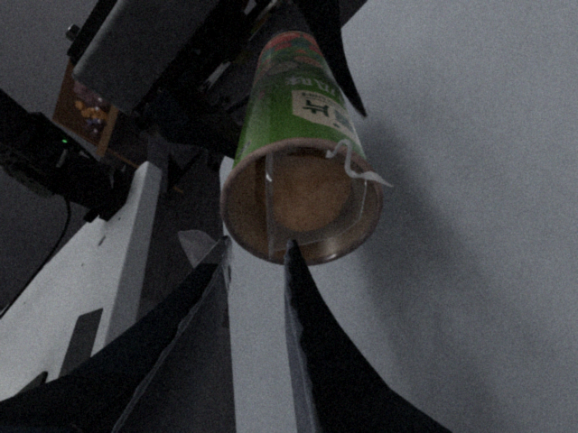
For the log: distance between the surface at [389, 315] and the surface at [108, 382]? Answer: 17.5cm
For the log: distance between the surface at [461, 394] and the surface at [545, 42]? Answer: 23.2cm
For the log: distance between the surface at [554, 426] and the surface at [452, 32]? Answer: 29.7cm
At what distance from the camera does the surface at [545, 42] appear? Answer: 21.4cm
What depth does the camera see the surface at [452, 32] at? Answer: 28.2cm
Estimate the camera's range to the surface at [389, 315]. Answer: 20.2cm
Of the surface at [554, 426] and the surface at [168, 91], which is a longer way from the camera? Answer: The surface at [168, 91]
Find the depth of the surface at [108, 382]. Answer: 6.1cm
